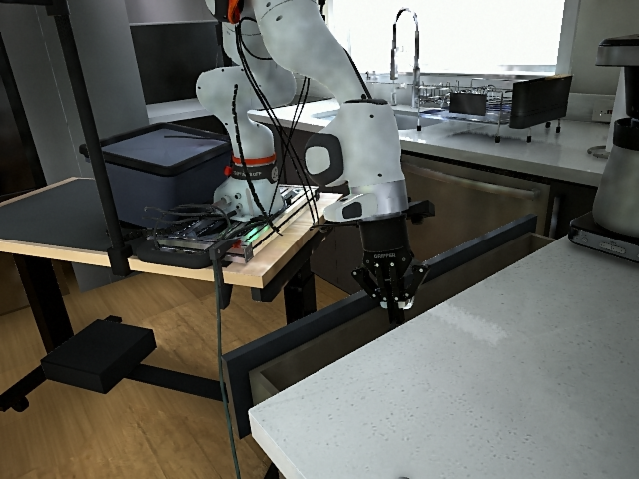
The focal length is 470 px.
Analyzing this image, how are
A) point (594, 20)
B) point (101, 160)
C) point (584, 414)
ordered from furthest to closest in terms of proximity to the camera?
point (594, 20) → point (101, 160) → point (584, 414)

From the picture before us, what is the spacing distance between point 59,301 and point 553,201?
1.86m

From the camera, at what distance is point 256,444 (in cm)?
163.6

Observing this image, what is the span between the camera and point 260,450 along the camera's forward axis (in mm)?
1611

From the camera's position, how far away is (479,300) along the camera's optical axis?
2.282ft

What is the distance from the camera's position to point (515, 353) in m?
0.58

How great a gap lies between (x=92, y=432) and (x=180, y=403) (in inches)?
12.56

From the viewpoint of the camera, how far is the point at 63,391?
195.3 centimetres

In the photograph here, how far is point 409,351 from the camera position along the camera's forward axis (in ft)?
1.96

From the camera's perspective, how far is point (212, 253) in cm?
105.7

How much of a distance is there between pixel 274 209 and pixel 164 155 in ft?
1.13

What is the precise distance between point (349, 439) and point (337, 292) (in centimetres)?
208.1

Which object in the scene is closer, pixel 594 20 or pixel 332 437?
pixel 332 437

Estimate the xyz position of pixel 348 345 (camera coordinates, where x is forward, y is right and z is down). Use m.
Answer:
(0.800, 0.050, 0.181)

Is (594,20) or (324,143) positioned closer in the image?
(324,143)

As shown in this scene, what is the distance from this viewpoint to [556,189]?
1337 mm

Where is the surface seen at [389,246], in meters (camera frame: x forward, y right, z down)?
(0.713, 0.107, 0.011)
